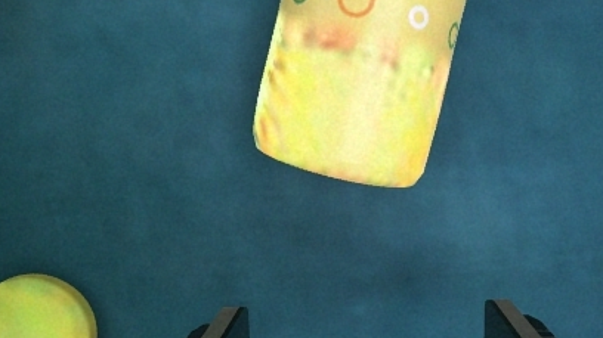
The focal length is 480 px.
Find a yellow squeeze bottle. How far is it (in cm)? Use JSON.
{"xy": [389, 62], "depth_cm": 13.3}
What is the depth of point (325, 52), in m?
0.13
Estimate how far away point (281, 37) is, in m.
0.14
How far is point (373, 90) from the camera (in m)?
0.13
